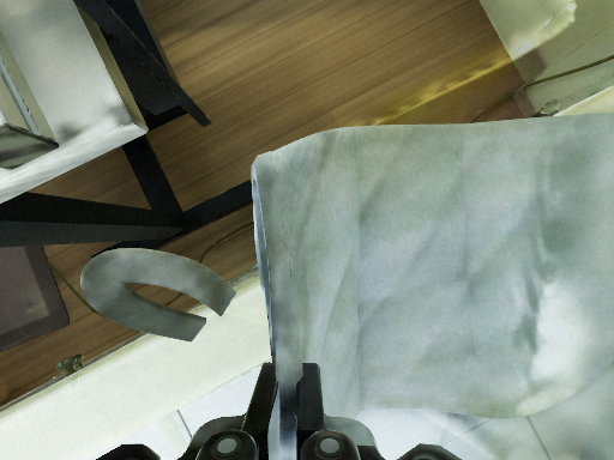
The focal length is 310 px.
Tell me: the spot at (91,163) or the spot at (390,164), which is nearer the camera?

the spot at (390,164)

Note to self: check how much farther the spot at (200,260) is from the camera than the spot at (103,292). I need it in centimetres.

105.5 cm

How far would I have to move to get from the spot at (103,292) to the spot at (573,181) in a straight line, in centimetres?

27.1 cm

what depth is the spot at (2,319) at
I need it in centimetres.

113.6 cm

